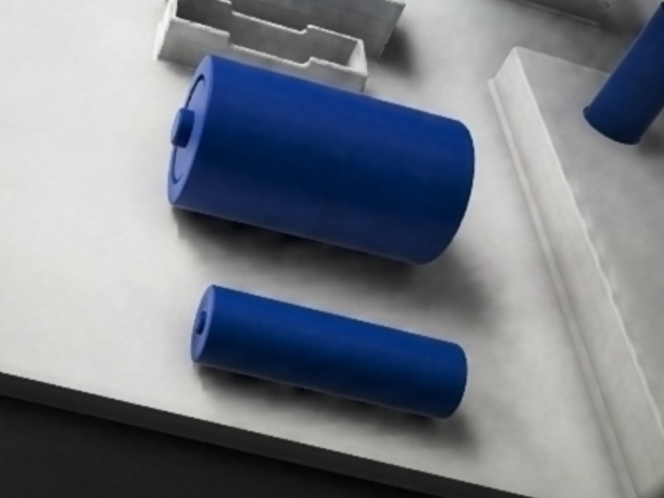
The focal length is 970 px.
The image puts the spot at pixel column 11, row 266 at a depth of 17.8 centimetres.
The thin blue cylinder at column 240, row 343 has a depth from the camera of 17.3 centimetres.
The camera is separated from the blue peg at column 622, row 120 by 27.5 centimetres.
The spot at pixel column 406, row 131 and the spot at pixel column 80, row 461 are 9.3 centimetres apart.
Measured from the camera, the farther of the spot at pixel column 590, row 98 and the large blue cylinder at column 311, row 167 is the spot at pixel column 590, row 98.
